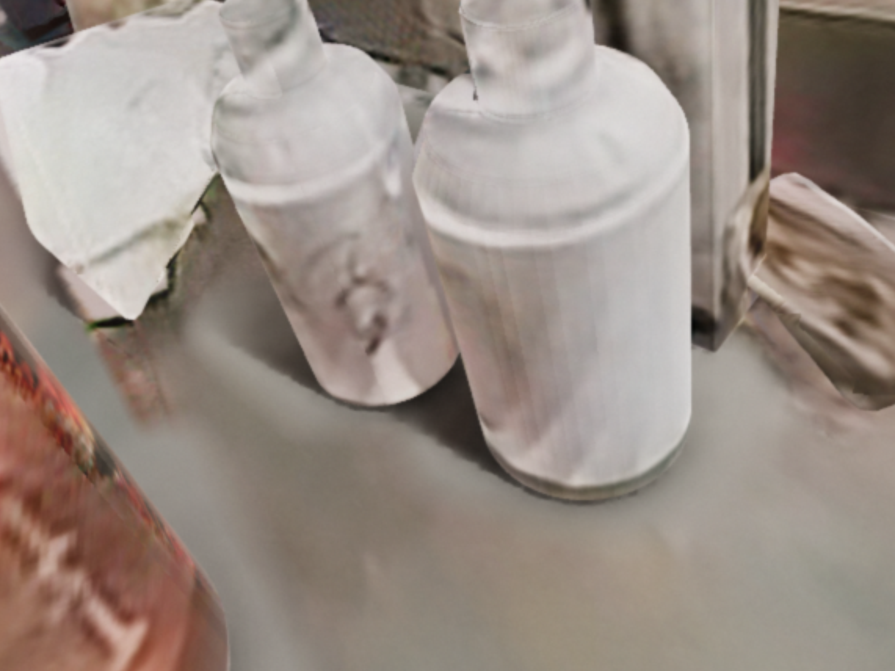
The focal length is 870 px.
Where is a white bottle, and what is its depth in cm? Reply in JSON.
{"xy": [529, 203], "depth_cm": 15.3}
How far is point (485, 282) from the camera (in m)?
0.170
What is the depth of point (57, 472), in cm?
14.4
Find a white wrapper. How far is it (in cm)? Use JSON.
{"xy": [96, 88], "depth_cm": 31.7}
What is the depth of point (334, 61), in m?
0.203
